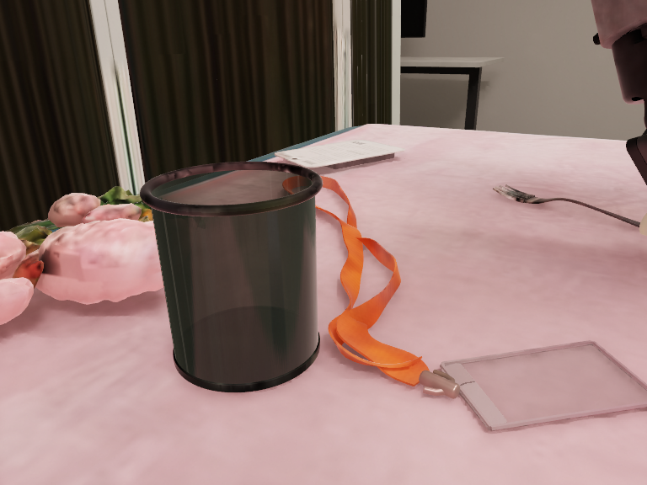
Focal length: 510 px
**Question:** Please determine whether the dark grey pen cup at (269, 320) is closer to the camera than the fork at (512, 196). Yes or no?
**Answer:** yes

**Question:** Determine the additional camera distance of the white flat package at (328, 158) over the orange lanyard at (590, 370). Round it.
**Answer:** 0.43 metres

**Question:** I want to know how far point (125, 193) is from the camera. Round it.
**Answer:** 0.42 metres

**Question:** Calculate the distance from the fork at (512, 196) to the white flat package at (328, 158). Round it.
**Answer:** 0.25 metres

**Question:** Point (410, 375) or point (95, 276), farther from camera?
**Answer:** point (95, 276)

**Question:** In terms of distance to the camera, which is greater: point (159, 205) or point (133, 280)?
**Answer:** point (133, 280)

